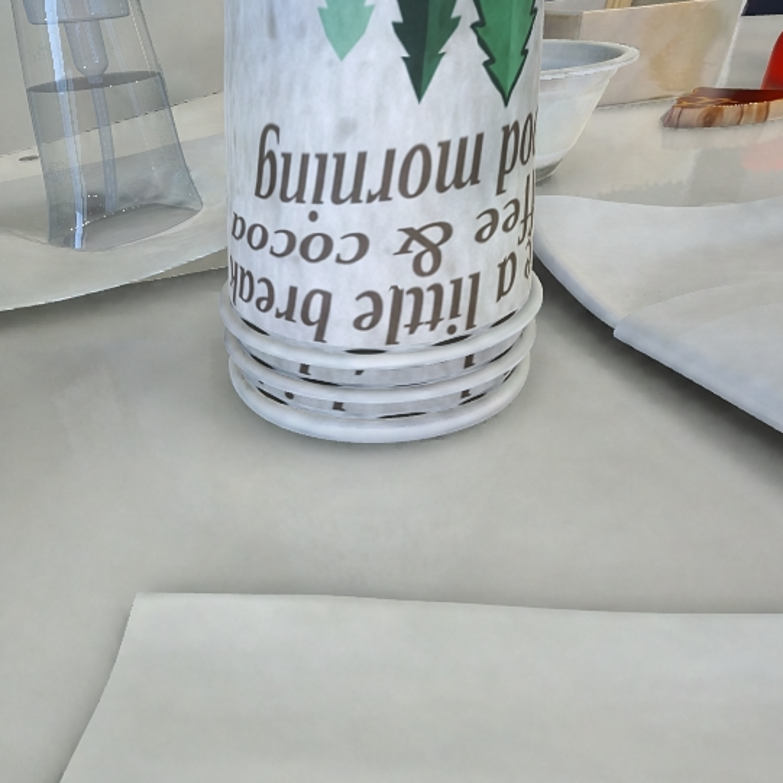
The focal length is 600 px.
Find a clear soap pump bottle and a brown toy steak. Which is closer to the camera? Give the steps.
Clear soap pump bottle: pixel (81, 12), depth: about 22.2 cm
Brown toy steak: pixel (689, 106), depth: about 38.5 cm
Comparison: 22.2 < 38.5
Closer: clear soap pump bottle
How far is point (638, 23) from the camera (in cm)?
42.6
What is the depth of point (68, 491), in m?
0.14
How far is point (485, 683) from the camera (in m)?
0.10
